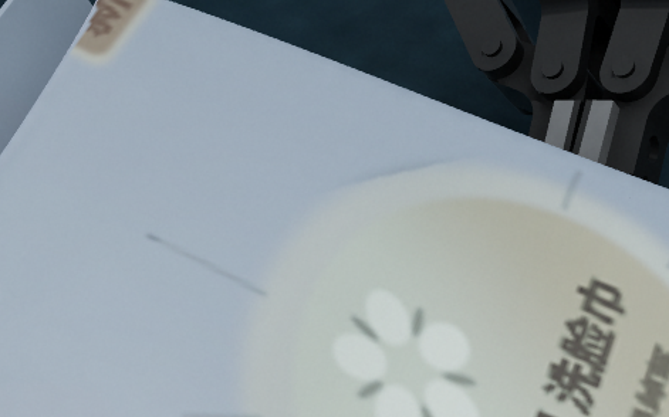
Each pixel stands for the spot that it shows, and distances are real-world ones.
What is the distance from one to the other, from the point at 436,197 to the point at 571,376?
0.038 m

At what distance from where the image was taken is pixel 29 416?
16.5 cm

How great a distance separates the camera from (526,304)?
6.88 inches

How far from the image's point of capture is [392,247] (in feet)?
0.589

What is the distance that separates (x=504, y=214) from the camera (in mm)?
183

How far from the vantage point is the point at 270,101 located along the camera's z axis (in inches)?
7.63

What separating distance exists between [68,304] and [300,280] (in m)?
0.037

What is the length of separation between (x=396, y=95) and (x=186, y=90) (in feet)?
0.124

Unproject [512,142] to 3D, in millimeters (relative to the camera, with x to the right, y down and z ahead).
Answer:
(32, -12, 192)

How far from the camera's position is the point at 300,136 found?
0.190 m

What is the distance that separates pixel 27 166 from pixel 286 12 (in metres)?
0.242

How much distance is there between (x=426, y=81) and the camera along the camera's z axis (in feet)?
1.248

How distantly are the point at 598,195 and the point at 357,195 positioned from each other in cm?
4.3

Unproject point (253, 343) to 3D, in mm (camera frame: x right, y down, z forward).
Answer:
(-13, 22, 171)

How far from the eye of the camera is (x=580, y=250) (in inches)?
7.09

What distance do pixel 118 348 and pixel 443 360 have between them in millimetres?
51

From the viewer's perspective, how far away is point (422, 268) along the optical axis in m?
0.178

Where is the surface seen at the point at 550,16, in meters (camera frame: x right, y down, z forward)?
(0.051, -0.046, 0.252)
